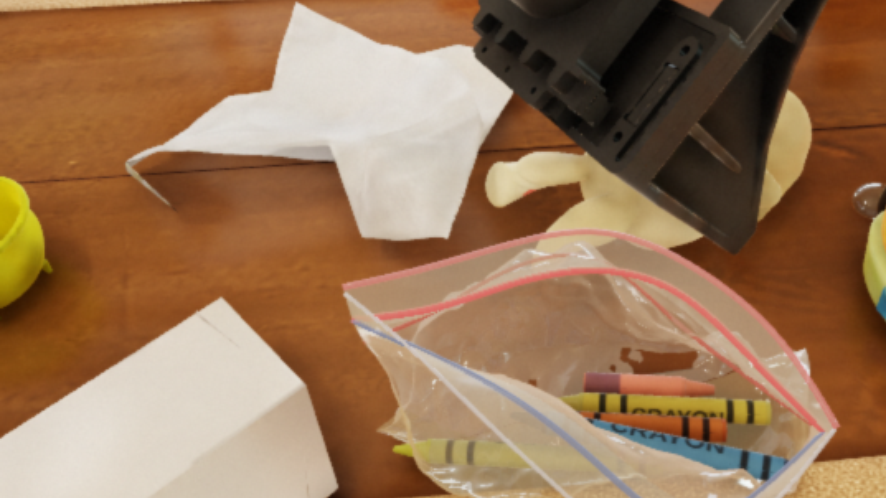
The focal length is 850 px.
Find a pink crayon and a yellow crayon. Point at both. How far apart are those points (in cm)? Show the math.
Pink crayon: at (603, 383), depth: about 28.9 cm
Yellow crayon: at (678, 408), depth: about 28.0 cm
Offset in the image plane: about 2.5 cm
Depth offset = 28.9 - 28.0 = 0.9 cm
Total distance = sqrt(offset in the image plane^2 + depth offset^2) = sqrt(2.5^2 + 0.9^2) = 2.7 cm
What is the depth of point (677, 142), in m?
0.23
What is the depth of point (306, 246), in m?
0.36
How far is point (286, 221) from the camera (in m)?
0.37
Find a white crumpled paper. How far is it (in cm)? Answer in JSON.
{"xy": [330, 106], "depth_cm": 40.4}
